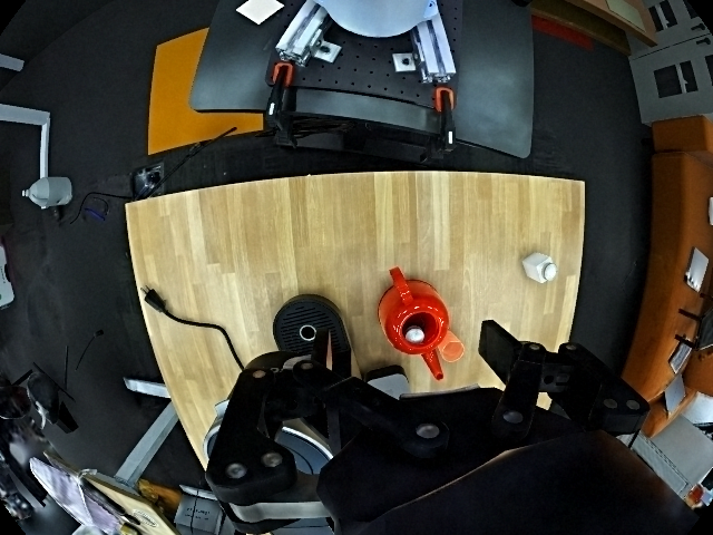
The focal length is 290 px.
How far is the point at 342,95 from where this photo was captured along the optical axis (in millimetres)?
401

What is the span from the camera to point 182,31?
941 mm

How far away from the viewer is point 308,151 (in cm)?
111.8

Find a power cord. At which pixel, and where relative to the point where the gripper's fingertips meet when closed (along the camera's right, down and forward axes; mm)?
(153, 302), offset (-414, 28, 291)

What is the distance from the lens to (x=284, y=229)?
0.46 metres

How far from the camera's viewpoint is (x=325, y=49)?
1.190 feet

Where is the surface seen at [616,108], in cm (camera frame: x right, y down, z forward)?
(153.1, -93.4, 105.2)

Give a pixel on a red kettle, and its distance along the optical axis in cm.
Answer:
[394,304], 41.9 cm

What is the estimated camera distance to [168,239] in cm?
45.4

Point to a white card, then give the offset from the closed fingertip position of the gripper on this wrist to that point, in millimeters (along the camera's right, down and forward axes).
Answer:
[262,7], offset (-194, -494, 181)

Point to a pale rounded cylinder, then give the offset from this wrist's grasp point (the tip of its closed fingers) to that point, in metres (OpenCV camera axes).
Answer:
[42,196], offset (-1.709, -0.418, 0.713)

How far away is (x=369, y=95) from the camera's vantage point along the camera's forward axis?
397mm

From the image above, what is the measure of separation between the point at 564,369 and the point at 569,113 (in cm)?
162.7

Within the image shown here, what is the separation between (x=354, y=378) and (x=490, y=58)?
1.814 ft

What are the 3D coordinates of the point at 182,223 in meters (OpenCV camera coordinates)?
(-0.307, -0.077, 0.449)

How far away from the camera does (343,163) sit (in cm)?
113.3

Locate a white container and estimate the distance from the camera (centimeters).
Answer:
[538, 269], 42.8 centimeters

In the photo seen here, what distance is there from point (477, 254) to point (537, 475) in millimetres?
483

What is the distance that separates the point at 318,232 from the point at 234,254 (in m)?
0.15

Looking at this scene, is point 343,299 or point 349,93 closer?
point 349,93

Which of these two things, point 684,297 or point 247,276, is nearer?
point 247,276

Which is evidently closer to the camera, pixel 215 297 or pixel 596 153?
pixel 215 297
